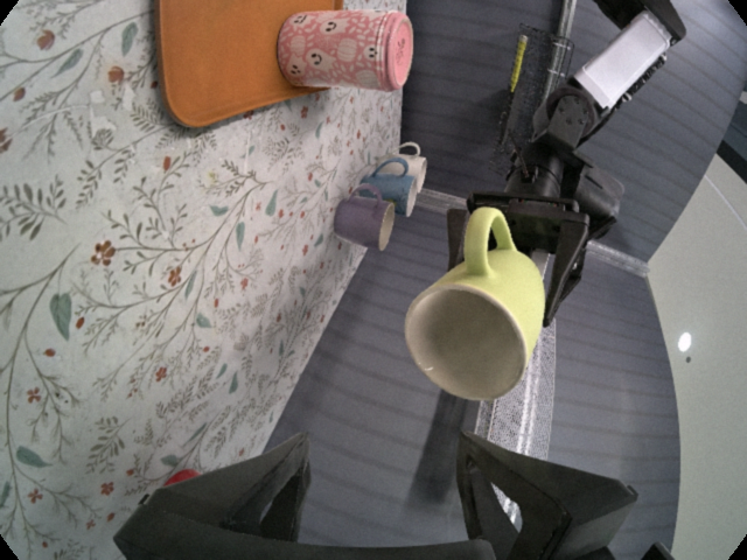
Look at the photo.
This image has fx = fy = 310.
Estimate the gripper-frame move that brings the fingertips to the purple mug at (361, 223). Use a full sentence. The three-part move needed to put the fingertips on the purple mug at (361, 223) is 2.5 cm left, 11.2 cm up and 41.0 cm forward.
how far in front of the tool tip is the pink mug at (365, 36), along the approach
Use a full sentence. The forward offset of the pink mug at (365, 36) from the gripper's fingertips along the approach axis is 13.2 cm.
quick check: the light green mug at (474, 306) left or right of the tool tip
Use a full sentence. The lateral correction needed for the light green mug at (474, 306) is to the right.
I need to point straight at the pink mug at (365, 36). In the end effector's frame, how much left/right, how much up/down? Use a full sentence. To line the gripper up with the pink mug at (365, 36) in its own frame, it should move 1.1 cm left and 26.5 cm up.
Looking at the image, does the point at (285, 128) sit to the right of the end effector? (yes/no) No.
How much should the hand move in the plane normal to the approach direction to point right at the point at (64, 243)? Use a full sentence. To line the gripper up with the point at (64, 243) in its own frame, it should move 19.0 cm left and 9.0 cm up.
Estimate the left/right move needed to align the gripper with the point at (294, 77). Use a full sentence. The off-center distance of the point at (294, 77) from the gripper centerline is 8.5 cm left.
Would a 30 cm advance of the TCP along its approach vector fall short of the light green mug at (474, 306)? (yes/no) No.
